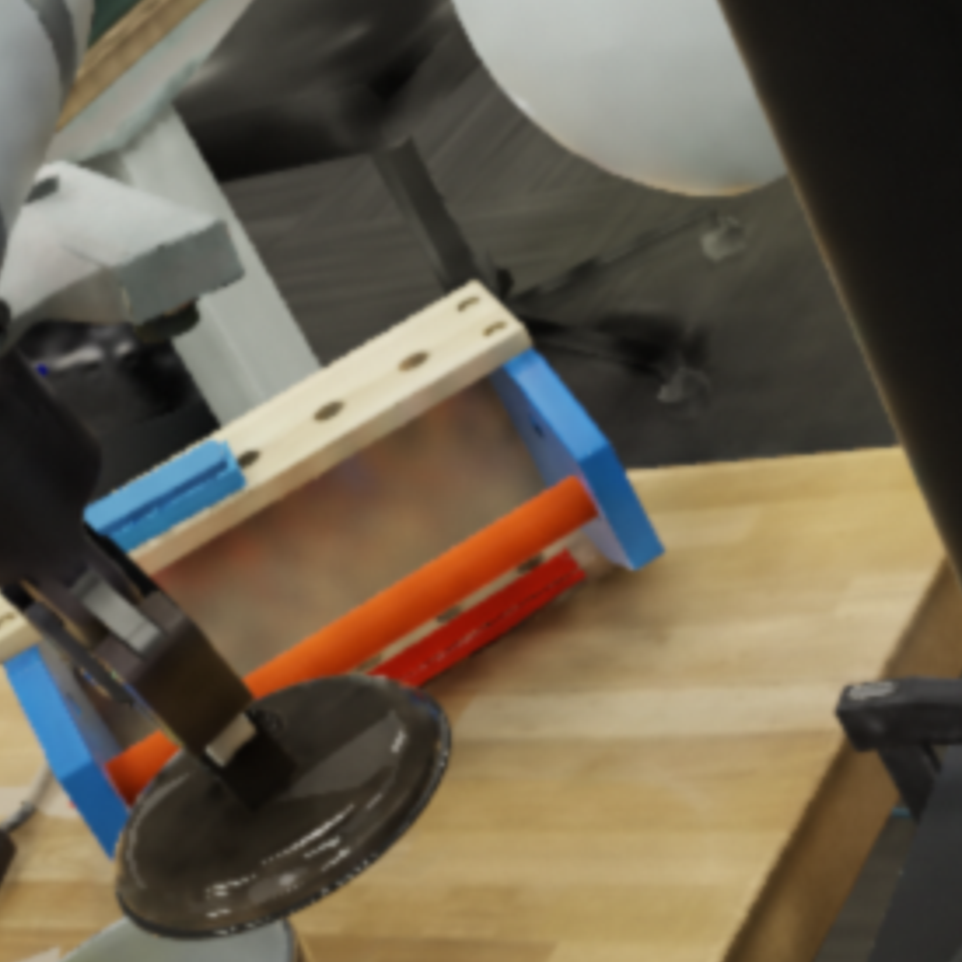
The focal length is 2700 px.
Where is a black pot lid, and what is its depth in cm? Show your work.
Location: (211, 844)
Opposite edges: (122, 910), (436, 701)
Apparent span = sqrt((436 - 122)**2 + (910 - 701)**2) = 377 px
True span ~ 12.3 cm
Distance from the camera = focal length * true span / apparent span = 2700 * 12.3 / 377 = 88.1 cm
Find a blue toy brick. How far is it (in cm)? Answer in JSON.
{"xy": [222, 474], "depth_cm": 109.0}
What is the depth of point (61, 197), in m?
0.870
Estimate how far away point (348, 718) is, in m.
0.923
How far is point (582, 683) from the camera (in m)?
1.101
